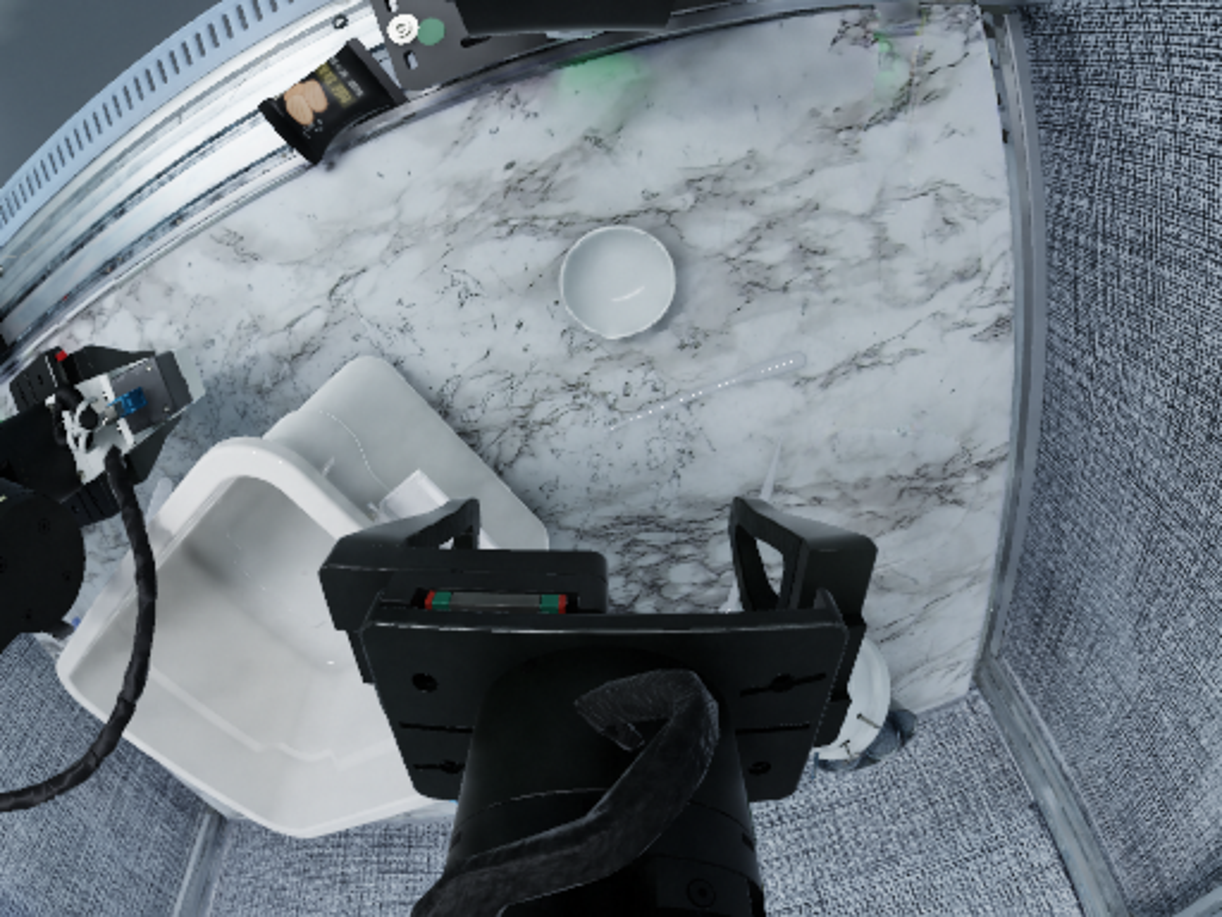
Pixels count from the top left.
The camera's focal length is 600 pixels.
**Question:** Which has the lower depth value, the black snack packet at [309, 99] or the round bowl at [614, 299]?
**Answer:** The black snack packet, by the look of it.

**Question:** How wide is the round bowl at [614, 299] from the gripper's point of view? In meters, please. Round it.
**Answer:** Roughly 0.06 meters.

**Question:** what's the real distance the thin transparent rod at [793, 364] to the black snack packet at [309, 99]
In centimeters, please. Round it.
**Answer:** Just about 32 centimeters.

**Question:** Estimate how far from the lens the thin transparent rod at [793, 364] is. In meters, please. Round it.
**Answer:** Around 0.36 meters.

